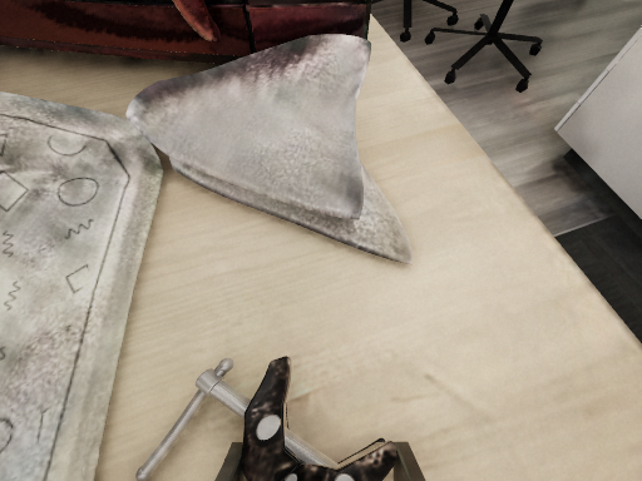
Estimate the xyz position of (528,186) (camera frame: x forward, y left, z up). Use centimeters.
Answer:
(132.8, -91.1, 24.0)

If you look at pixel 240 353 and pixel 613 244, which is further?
pixel 613 244

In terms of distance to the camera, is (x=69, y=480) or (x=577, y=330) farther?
(x=577, y=330)

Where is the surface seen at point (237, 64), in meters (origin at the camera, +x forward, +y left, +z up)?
(0.255, 0.070, 0.149)

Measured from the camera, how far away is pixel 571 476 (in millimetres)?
158

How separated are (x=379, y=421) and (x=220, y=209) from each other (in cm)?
18.1

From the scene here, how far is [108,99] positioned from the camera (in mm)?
298

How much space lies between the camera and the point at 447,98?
1610mm

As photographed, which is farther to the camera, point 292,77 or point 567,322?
point 292,77

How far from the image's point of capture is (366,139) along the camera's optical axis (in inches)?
10.77

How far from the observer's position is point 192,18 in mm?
225

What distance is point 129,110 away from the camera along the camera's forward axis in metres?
0.219

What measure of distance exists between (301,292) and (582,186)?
5.369 feet

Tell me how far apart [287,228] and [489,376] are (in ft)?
0.532

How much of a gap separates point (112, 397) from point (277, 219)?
0.490ft

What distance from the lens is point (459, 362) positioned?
0.184m

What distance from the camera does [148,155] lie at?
24.7 centimetres
